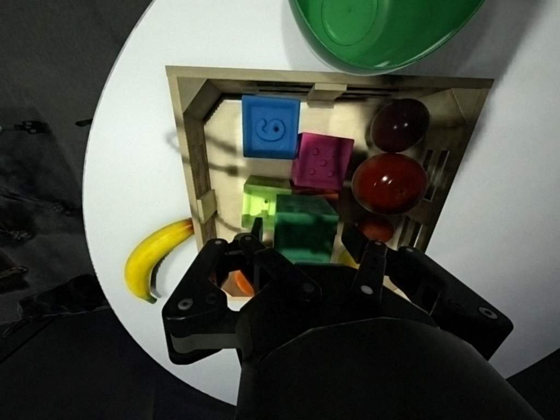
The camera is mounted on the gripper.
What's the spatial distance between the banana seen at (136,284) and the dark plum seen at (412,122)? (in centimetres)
42
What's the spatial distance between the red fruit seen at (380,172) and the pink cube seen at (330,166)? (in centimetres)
5
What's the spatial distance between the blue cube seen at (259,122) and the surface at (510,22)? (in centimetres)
30
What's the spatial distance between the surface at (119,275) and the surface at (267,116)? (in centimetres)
36
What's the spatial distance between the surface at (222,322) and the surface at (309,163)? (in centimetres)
16
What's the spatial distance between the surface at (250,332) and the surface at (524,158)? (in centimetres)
41
